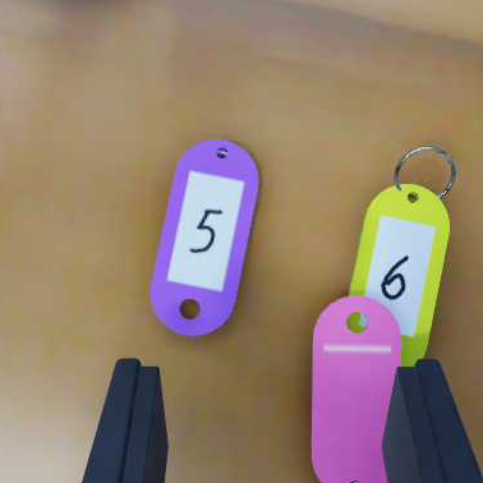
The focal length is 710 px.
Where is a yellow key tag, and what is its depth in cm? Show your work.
Position in the image: (410, 233)
Edge pixels: (359, 244), (443, 261)
Size in the image = sqrt((443 - 359)**2 + (261 - 244)**2) = 86 px
True size ~ 2.1 cm
Distance = focal length * true size / size in the image = 710 * 2.1 / 86 = 17.3 cm
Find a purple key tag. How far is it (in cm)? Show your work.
Position in the image: (225, 220)
Edge pixels: (184, 334), (224, 140)
Size in the image = sqrt((224 - 184)**2 + (334 - 140)**2) = 198 px
True size ~ 4.9 cm
Distance = focal length * true size / size in the image = 710 * 4.9 / 198 = 17.6 cm
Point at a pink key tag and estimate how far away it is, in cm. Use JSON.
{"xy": [354, 455], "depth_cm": 17.1}
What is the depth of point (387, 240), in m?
0.176
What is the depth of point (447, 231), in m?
0.176
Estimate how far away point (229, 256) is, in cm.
17.6
